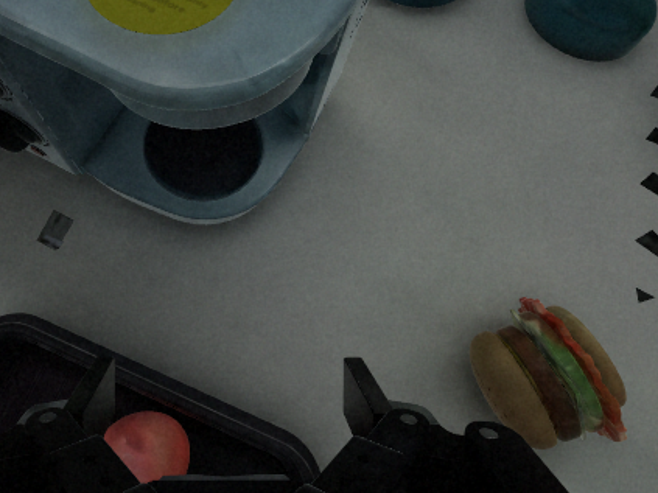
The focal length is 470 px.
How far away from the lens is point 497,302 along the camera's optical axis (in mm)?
386

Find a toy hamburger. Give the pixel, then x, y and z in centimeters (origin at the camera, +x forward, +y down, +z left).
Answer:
[549, 380], at (30.4, 6.6, -10.9)

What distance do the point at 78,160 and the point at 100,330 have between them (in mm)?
119

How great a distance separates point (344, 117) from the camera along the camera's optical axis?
0.40m

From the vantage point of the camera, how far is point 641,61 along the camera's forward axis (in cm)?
48.1

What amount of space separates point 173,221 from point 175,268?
0.117 ft

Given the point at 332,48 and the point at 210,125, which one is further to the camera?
the point at 332,48

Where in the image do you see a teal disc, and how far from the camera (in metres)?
(596,28), 0.441 metres

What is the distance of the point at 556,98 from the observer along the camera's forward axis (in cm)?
44.8

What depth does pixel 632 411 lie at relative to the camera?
389mm

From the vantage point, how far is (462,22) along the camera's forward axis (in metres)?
0.45

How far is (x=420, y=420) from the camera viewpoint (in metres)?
0.14

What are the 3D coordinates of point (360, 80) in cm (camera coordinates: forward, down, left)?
(40.9, -15.1, -1.8)

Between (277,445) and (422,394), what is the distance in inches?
4.34

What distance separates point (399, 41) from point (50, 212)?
337mm

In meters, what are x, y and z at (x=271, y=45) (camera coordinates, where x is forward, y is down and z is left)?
(0.159, -0.074, 0.023)

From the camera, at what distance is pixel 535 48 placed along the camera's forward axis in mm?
460
